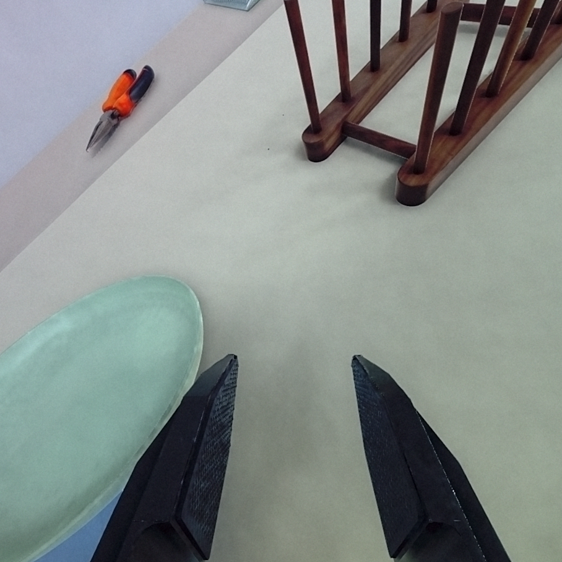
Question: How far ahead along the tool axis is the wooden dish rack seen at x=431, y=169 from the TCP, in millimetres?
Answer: Depth-wise, along the approach, the wooden dish rack seen at x=431, y=169 lies in front of the fingers by 123 mm.

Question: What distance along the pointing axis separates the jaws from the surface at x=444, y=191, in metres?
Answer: The approach-axis offset between the TCP and the surface at x=444, y=191 is 0.13 m.

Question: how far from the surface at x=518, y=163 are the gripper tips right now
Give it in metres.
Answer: Right now, the surface at x=518, y=163 is 0.21 m from the gripper tips.

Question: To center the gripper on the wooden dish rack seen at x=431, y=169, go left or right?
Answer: The wooden dish rack seen at x=431, y=169 is positioned to the gripper's right.

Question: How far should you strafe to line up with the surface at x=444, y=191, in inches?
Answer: The side-to-side move that centers the gripper on the surface at x=444, y=191 is 4 in to the right.

